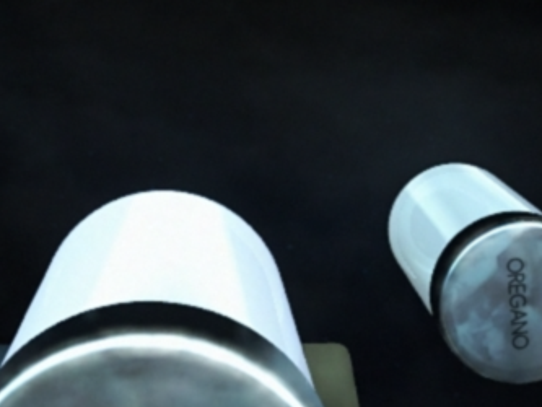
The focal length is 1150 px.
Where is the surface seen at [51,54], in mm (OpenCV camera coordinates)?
(-71, -48, 367)

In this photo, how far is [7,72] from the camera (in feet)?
1.205

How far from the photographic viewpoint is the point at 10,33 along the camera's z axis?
0.365 meters

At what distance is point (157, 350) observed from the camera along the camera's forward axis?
0.116 meters

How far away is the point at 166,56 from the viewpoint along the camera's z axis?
1.213 feet

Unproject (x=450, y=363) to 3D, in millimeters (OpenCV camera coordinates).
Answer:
(61, 55, 399)

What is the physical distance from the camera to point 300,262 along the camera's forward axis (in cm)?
38.8

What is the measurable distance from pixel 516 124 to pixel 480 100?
1.5 centimetres

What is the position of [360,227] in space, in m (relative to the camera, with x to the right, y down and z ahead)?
(0.030, 0.008, 0.386)

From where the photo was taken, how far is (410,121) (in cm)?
38.0

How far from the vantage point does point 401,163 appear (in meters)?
0.382

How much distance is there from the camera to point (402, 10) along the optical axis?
14.63 inches

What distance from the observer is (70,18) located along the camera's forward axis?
0.365 metres

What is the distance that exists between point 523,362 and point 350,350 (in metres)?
0.099
